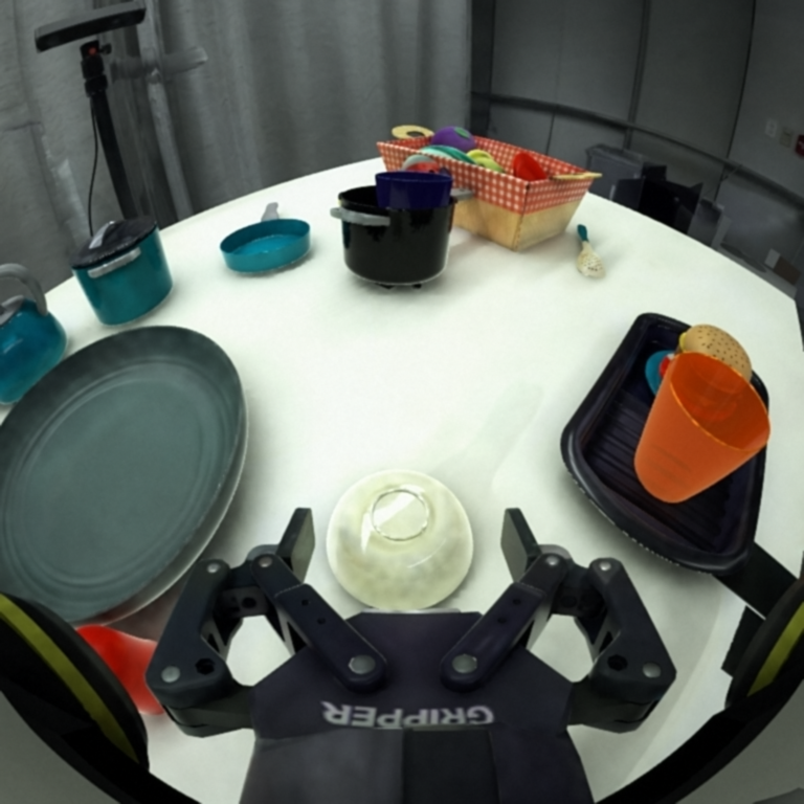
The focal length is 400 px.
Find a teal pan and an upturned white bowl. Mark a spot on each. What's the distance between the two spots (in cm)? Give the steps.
Teal pan: pixel (261, 239), depth ≈ 47.9 cm
Upturned white bowl: pixel (372, 526), depth ≈ 18.1 cm
Gap across the image ≈ 32.8 cm
Depth gap = 47.9 − 18.1 = 29.8 cm
Distance = √(gap across the image² + depth gap²) = √(32.8² + 29.8²) = 44.3 cm
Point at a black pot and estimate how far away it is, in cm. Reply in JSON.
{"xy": [373, 253], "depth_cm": 34.3}
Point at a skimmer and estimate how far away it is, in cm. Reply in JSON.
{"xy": [588, 253], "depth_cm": 43.8}
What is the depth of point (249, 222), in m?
0.532
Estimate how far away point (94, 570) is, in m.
0.179
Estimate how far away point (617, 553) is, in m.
0.201
